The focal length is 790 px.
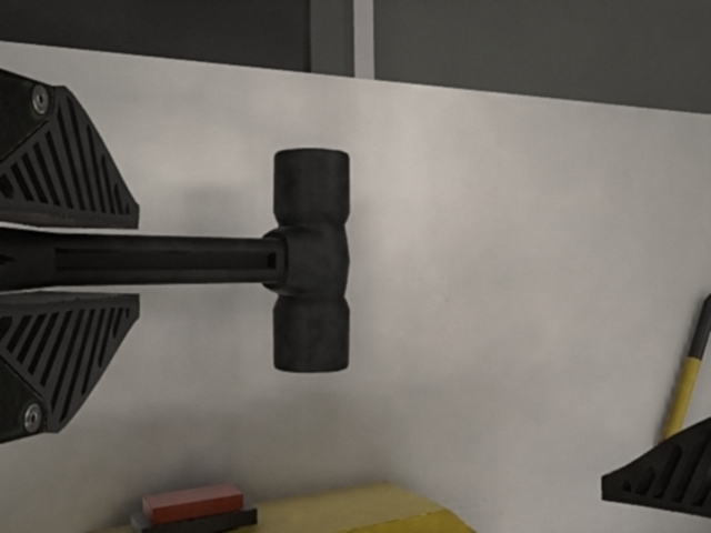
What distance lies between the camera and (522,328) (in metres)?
0.343

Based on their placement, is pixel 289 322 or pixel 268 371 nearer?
pixel 289 322

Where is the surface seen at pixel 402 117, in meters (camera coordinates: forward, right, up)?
(0.316, 0.019, 0.060)

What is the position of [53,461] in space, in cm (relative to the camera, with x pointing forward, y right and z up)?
(25.6, -9.8, -6.3)

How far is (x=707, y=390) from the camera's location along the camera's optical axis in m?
0.396

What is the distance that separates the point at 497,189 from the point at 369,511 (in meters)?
0.145

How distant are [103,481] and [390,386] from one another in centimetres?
11.2

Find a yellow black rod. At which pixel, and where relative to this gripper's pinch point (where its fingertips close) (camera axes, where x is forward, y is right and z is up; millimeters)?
(689, 383), offset (185, 227, -58)

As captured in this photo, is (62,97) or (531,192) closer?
(62,97)

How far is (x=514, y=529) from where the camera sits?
341 millimetres

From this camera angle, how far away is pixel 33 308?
0.485 feet

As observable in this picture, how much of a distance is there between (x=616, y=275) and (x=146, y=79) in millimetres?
227

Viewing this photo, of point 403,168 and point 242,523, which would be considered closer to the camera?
point 242,523

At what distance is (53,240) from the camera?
0.190m

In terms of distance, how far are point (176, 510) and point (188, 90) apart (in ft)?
0.465

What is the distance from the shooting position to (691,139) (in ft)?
1.283

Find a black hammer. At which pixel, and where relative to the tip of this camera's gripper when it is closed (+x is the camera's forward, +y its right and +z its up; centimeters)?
(311, 272), offset (4.1, 5.3, -0.3)

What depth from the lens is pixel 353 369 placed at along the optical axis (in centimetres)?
30.6

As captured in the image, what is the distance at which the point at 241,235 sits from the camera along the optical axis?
0.285m
